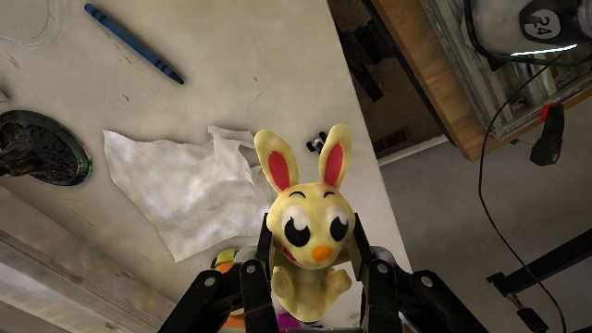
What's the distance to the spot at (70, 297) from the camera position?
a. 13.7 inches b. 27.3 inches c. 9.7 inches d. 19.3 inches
c
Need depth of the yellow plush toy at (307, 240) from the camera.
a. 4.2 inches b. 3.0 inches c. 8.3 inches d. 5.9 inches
a
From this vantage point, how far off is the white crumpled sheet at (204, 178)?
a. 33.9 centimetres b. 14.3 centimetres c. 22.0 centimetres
c
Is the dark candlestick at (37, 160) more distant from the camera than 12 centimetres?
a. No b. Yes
b
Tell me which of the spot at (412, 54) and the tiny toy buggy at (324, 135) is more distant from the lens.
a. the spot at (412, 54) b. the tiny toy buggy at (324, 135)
a
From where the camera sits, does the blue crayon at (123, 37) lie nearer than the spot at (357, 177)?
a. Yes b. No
a
